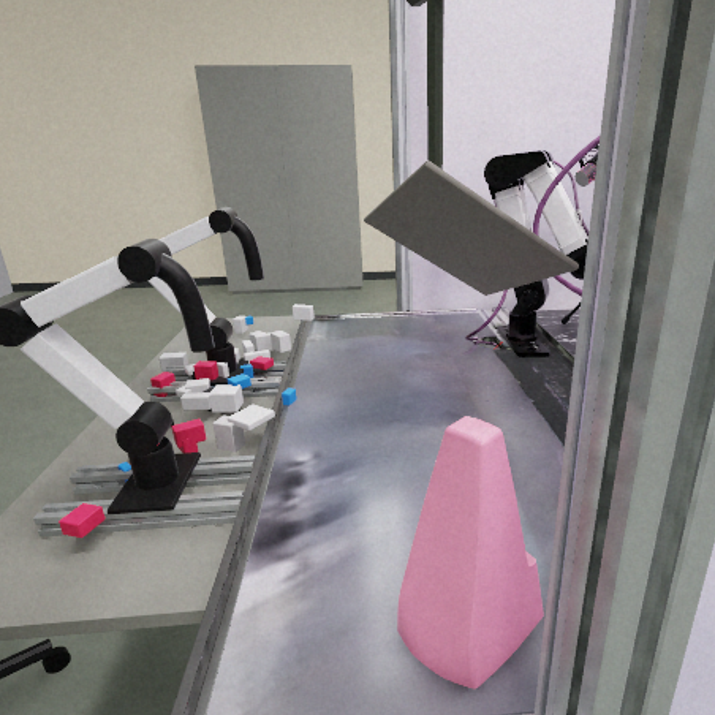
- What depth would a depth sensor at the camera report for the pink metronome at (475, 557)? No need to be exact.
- roughly 0.40 metres
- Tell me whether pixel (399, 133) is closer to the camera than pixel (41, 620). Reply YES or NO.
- NO
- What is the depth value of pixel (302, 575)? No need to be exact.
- roughly 0.56 metres
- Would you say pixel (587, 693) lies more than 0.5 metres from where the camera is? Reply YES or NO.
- NO
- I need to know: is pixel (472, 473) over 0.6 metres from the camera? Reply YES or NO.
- NO
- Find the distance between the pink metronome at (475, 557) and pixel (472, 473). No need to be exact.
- roughly 0.07 metres
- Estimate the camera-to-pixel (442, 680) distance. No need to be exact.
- roughly 0.43 metres
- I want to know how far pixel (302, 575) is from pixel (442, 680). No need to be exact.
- roughly 0.19 metres
